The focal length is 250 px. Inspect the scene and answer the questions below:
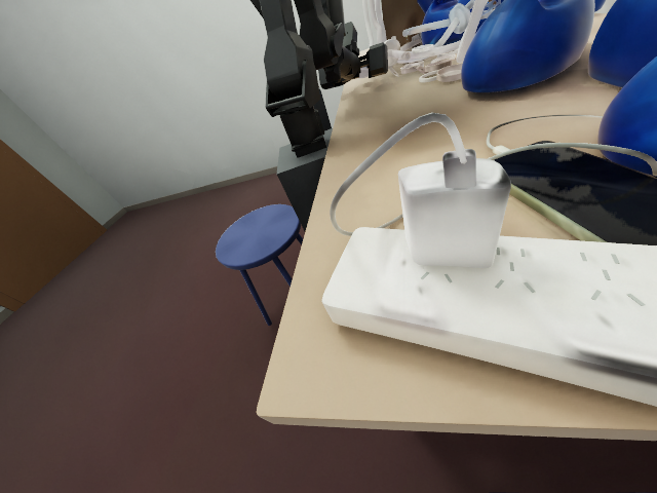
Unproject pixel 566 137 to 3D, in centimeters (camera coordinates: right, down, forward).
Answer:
(26.3, -12.1, 27.3)

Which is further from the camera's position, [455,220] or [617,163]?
[617,163]

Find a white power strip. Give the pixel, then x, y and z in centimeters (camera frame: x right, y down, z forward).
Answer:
[588, 339], at (11.9, 4.2, 11.2)

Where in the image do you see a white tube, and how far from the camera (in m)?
[392,54], 0.686 m

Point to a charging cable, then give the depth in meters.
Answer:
[456, 167], 0.118 meters

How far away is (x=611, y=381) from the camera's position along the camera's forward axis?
0.11 m

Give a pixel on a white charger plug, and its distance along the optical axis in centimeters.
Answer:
[448,230], 14.1 centimeters

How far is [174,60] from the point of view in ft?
6.08

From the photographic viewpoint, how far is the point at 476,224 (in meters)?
0.13

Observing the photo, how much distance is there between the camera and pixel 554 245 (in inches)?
5.90

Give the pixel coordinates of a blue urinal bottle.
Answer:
(512, 55)

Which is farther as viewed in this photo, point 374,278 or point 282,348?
point 282,348

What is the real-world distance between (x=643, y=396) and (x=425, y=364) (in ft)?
0.30

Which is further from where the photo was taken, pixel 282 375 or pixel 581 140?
pixel 581 140

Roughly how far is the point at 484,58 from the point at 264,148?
2159mm

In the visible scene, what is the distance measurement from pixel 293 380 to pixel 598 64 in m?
0.53

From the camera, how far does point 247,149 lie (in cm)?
228.9

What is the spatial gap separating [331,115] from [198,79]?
106.6 cm

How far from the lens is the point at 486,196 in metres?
0.12

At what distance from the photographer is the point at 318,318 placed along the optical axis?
202mm

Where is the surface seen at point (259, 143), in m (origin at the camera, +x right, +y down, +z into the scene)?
(-0.629, -0.937, 2.238)

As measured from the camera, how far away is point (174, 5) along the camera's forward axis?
1640 mm
